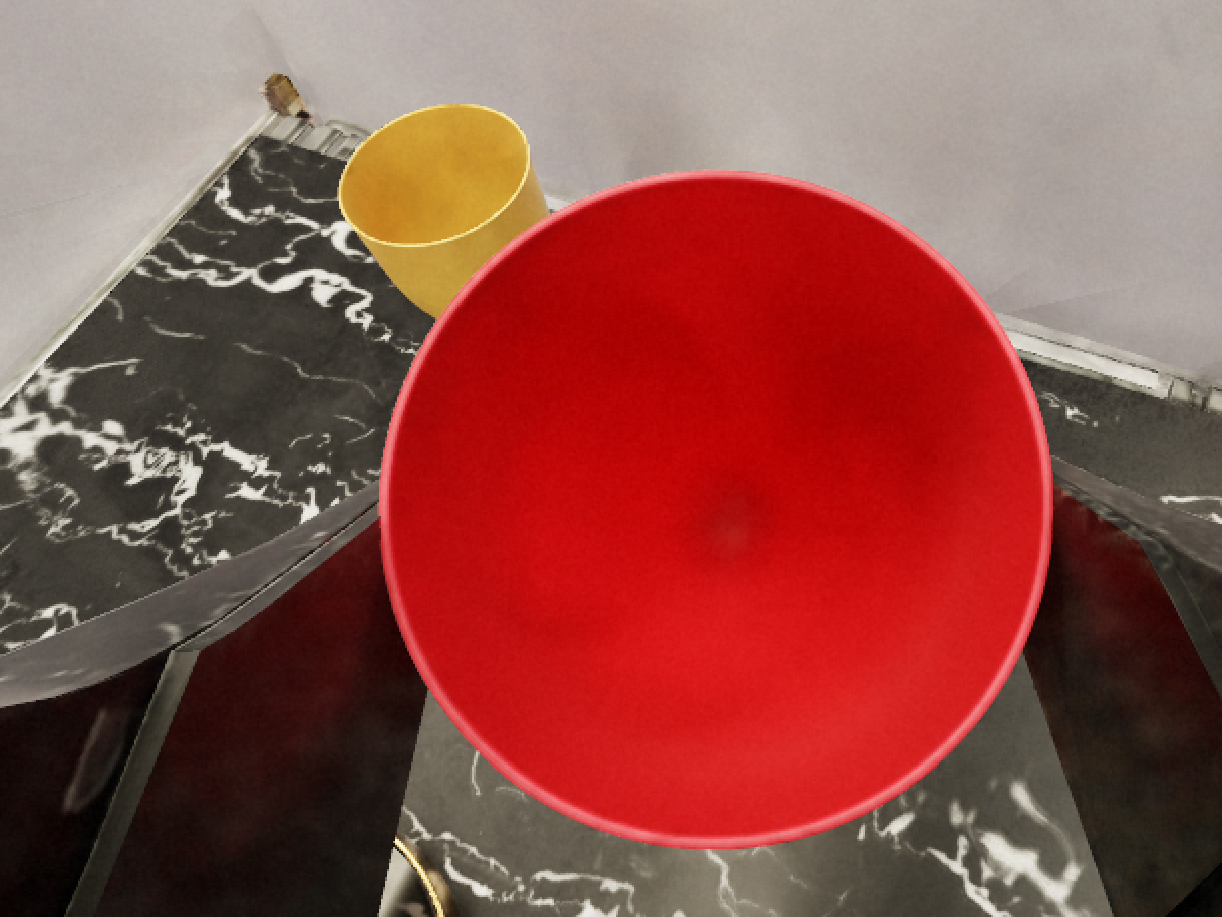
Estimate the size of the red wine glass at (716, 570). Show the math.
Real size ≈ 8.5 cm
Endpoints: (716, 169), (716, 848)
Size in the image = 848 - 169 = 679 px
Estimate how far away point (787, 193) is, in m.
0.129
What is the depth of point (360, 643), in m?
0.111
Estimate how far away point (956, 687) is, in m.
0.123
